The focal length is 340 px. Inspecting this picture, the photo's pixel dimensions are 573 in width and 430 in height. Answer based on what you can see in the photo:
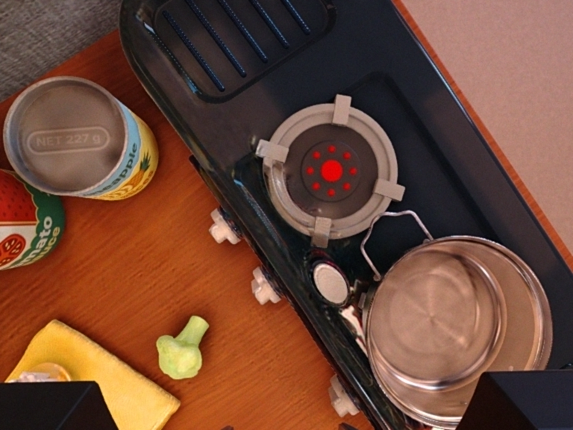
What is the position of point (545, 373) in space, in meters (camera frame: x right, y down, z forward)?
(0.034, 0.021, 0.044)

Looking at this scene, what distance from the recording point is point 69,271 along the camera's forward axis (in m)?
0.24

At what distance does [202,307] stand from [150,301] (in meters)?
0.04

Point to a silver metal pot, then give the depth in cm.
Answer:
[415,335], 20.1 cm

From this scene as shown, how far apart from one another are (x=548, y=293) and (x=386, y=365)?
0.12 m

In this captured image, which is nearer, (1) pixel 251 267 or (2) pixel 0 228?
(2) pixel 0 228

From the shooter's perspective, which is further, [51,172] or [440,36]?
[440,36]

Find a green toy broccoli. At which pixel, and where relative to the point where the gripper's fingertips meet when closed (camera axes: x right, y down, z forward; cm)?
[182,350], offset (-6.5, -0.5, 7.1)

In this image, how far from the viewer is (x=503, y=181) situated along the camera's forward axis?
212 mm

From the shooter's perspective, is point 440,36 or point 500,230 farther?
point 440,36

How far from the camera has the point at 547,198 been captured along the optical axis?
1022 millimetres

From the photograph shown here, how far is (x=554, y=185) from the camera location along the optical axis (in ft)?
3.36

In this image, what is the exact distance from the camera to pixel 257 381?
0.805 feet

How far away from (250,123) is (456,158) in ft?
0.42

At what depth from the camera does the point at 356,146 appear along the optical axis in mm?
205

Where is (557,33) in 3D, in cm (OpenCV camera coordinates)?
(83.4, -55.9, 103.1)

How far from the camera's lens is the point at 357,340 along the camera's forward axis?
0.21m

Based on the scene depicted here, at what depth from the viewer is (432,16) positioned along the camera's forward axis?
100.4 cm

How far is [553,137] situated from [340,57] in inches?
45.07
